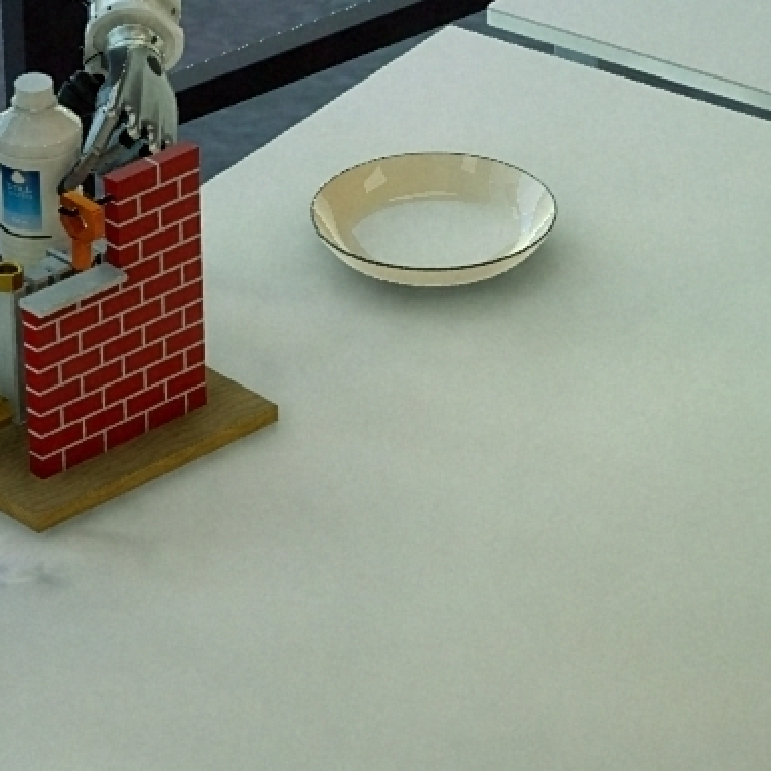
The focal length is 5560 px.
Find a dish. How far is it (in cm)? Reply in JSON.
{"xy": [455, 242], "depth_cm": 412.8}
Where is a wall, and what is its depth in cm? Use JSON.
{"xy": [139, 311], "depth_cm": 383.1}
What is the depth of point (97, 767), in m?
3.540
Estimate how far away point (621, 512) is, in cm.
380.8
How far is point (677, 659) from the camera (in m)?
3.646
